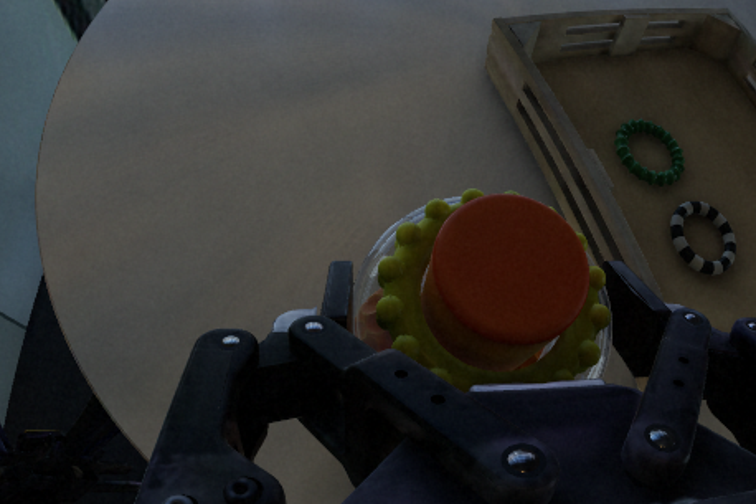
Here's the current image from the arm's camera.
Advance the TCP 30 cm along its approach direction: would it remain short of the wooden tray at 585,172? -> Nope
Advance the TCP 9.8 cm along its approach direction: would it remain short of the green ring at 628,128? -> Yep
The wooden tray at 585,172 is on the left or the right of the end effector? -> Right!
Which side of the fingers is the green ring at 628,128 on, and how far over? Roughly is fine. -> That's 17 cm right.
